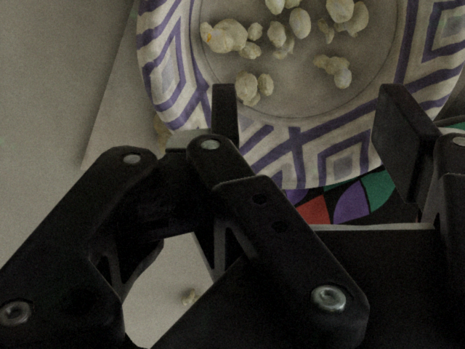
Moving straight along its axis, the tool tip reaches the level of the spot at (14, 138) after 104mm.
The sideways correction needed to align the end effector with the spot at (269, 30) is 2mm left.
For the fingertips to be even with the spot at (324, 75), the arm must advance 103mm.
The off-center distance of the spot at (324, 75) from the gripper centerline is 29mm right.
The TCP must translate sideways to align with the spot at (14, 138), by 142mm left.
